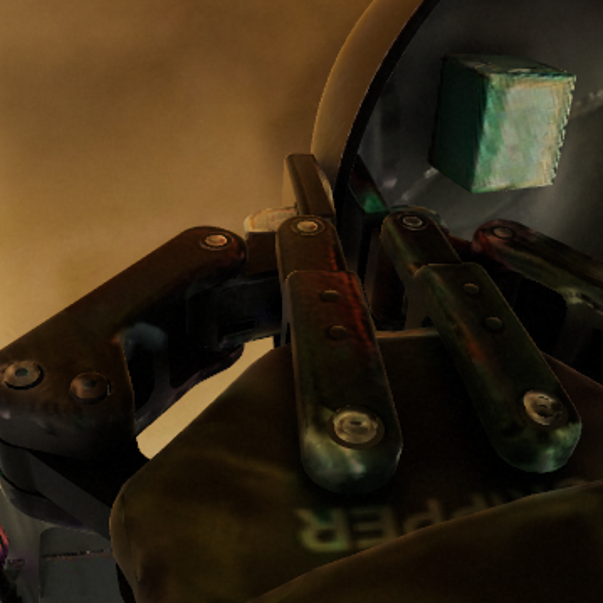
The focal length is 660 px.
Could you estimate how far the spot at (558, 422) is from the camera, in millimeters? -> 80 mm
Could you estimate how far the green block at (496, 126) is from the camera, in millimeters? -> 194 mm
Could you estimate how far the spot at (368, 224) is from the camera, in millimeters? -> 138 mm
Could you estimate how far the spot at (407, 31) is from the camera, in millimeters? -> 130 mm
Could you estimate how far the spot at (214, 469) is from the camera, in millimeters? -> 79 mm
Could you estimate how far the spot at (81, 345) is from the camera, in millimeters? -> 92 mm
